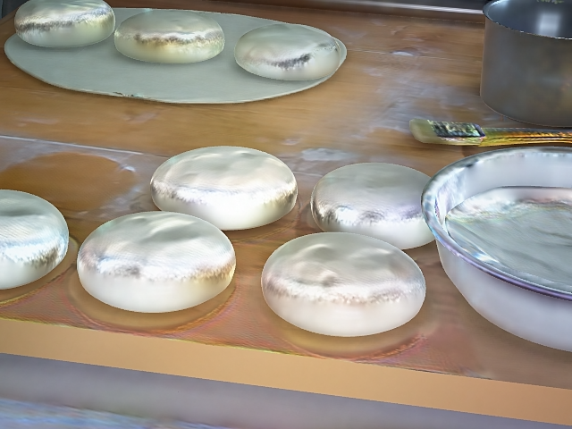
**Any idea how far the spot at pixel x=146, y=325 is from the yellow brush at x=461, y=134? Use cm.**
Around 36.8 cm, point to point.

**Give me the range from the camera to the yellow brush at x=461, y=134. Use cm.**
93.0 cm, roughly.

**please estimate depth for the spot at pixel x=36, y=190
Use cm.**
Somewhere near 83.4 cm.

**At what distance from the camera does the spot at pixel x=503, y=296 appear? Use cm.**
Roughly 63.6 cm from the viewpoint.

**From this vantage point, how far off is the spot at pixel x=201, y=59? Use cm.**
Looks like 109.1 cm.

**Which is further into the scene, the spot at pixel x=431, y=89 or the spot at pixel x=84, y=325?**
The spot at pixel x=431, y=89 is further.

